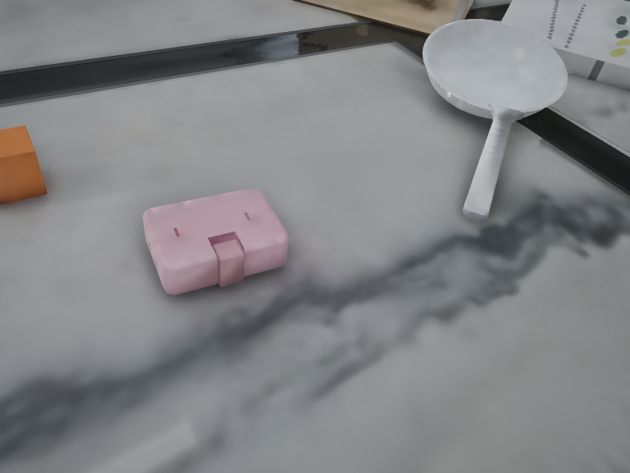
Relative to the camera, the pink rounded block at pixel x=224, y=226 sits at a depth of 0.270 metres.
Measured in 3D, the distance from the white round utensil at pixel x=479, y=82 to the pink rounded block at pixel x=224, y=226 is 0.298 metres.
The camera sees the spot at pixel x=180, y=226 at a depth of 0.266 metres.
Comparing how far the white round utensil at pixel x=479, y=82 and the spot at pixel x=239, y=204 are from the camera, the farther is the white round utensil at pixel x=479, y=82.
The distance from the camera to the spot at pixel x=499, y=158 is 0.360 metres.
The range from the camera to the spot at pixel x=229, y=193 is 0.289 metres.
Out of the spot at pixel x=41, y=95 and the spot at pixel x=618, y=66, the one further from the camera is the spot at pixel x=618, y=66.
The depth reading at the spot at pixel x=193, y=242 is 0.259 metres.
